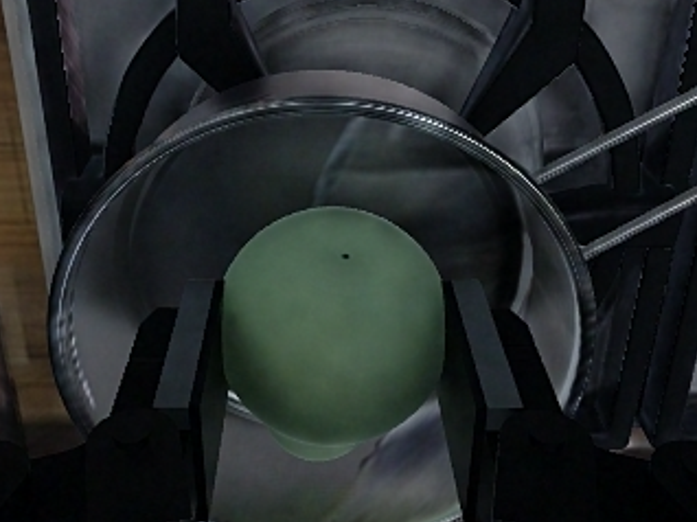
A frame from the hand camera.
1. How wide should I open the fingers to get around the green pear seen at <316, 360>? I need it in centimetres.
About 3.7 centimeters.
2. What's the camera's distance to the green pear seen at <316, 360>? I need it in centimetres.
About 13.6 centimeters.
